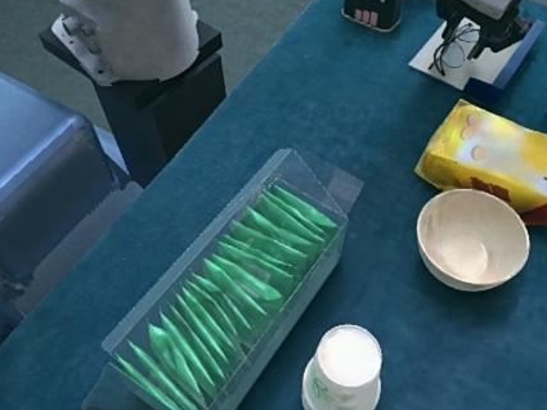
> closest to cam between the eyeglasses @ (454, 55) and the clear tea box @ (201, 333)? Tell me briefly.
Going with the clear tea box.
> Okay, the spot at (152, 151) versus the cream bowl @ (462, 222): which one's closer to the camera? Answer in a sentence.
It's the cream bowl @ (462, 222).
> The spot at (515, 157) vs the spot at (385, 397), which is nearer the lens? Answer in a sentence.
The spot at (385, 397) is closest.
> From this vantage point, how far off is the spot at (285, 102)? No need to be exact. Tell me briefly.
Roughly 78 cm from the viewpoint.
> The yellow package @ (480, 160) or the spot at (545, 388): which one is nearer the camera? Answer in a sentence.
The spot at (545, 388) is closer to the camera.
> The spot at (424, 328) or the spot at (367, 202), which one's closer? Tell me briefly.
Going with the spot at (424, 328).
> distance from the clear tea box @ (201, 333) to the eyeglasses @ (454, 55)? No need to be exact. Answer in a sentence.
It's about 55 cm.
